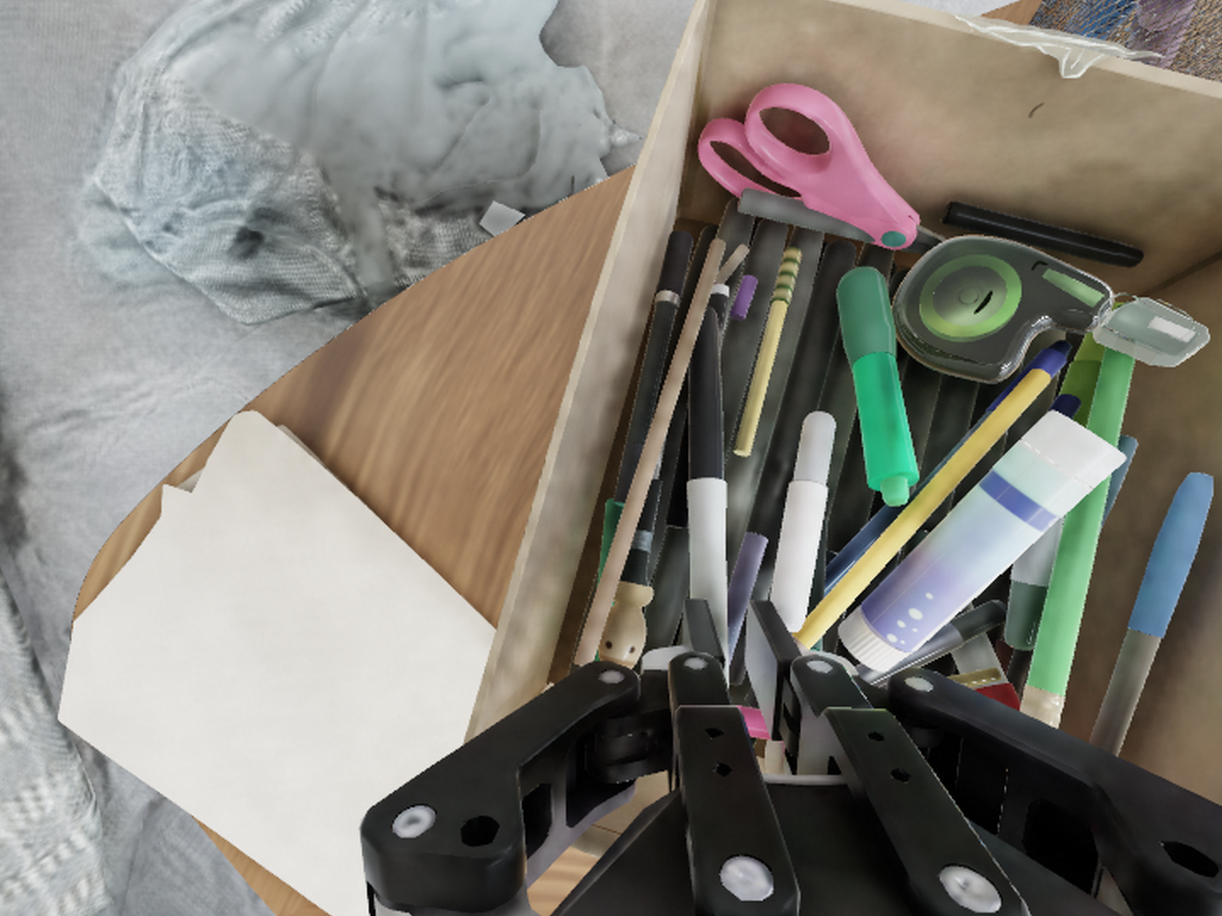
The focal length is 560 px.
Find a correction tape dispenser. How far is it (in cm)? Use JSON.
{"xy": [942, 327], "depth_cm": 19.4}
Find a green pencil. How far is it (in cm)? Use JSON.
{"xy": [1042, 680], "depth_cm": 16.5}
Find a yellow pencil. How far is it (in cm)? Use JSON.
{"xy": [935, 488], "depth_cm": 17.8}
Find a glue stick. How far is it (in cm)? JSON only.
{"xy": [995, 510], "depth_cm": 15.9}
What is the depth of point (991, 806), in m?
0.107
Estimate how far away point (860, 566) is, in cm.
17.5
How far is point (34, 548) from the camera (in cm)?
66.0
